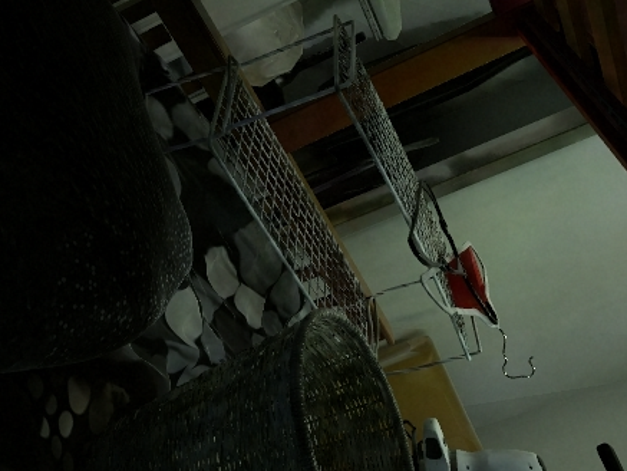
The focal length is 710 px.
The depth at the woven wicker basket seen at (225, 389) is 664mm.
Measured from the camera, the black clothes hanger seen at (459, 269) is 1100mm away.
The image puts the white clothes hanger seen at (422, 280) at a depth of 957mm.
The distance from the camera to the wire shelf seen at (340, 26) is 1048mm.
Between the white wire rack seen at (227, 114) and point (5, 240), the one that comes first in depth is point (5, 240).
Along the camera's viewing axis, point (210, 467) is 629mm out.
